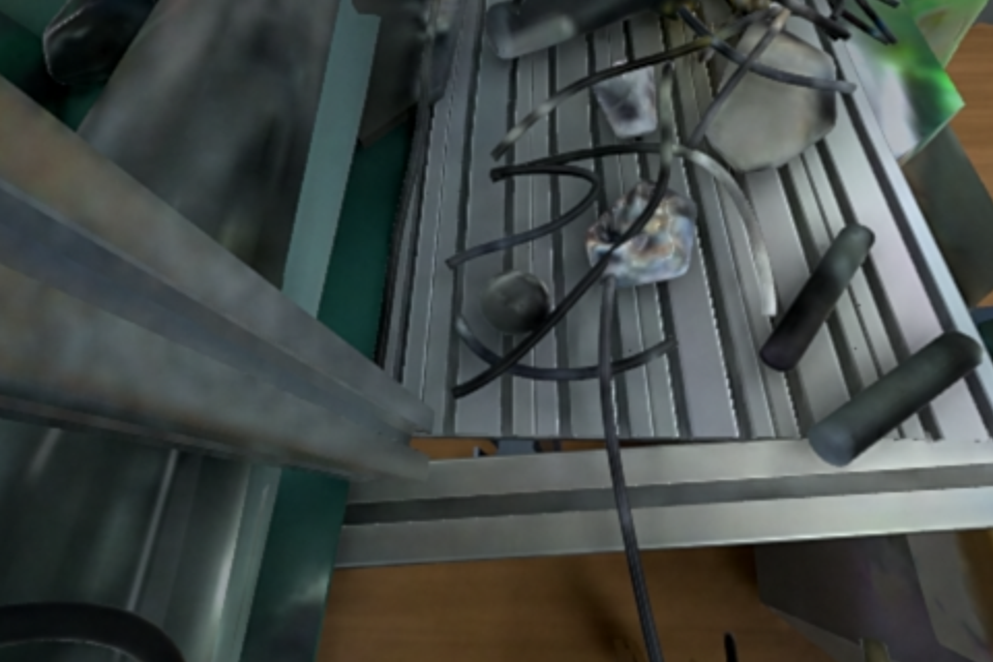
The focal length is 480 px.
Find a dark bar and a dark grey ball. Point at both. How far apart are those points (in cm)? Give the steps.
Dark bar: at (834, 278), depth: about 22.5 cm
Dark grey ball: at (509, 307), depth: about 21.3 cm
Offset across the image: about 15.1 cm
Depth offset = 22.5 - 21.3 = 1.2 cm
Distance = sqrt(offset across the image^2 + depth offset^2) = sqrt(15.1^2 + 1.2^2) = 15.1 cm
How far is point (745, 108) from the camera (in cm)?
26.9
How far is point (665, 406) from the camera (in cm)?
21.7
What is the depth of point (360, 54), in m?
0.292
